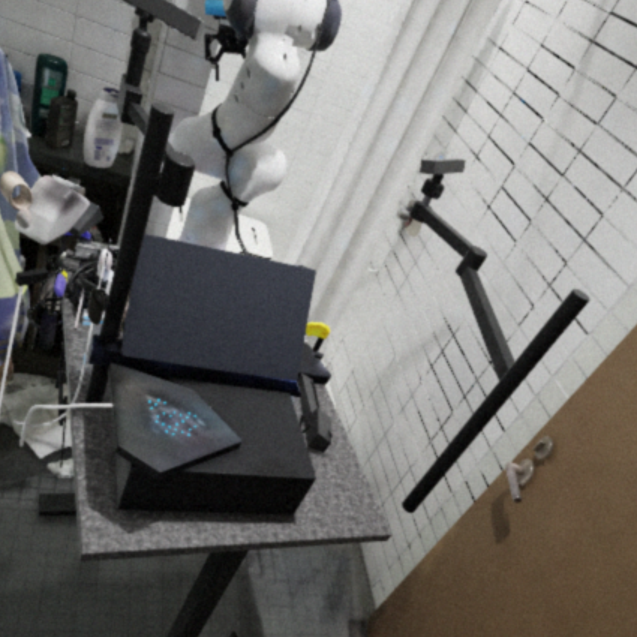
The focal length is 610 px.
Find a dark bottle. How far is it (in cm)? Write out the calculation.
Position in the image: (62, 111)
Opposite edges: (58, 149), (64, 96)
Span in the image = √((64 - 58)² + (149 - 96)²) = 53 px
Physical span ≈ 14.9 cm
Depth = focal length × physical span / span in the image = 610 × 14.9 / 53 = 171.5 cm
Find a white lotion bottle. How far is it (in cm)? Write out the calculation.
Position in the image: (99, 152)
Opposite edges: (95, 166), (110, 102)
Span in the image = √((110 - 95)² + (166 - 102)²) = 66 px
Physical span ≈ 19.0 cm
Depth = focal length × physical span / span in the image = 610 × 19.0 / 66 = 175.6 cm
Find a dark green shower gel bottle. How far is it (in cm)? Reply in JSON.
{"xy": [54, 87], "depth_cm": 174.3}
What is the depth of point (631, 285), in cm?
143.5
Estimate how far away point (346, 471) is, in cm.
132.7
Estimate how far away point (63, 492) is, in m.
2.079
